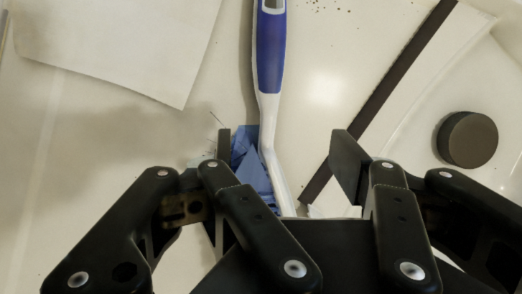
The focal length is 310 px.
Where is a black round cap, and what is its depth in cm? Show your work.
Pixel: (455, 136)
Edge pixels: (458, 166), (476, 112)
Apparent size = √((476 - 458)² + (166 - 112)²) = 57 px
Real size ≈ 5.0 cm
Distance from the camera = focal length × real size / apparent size = 310 × 5.0 / 57 = 27.2 cm
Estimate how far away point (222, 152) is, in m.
0.133
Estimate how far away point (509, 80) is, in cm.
28.9
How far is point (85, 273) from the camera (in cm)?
7.1
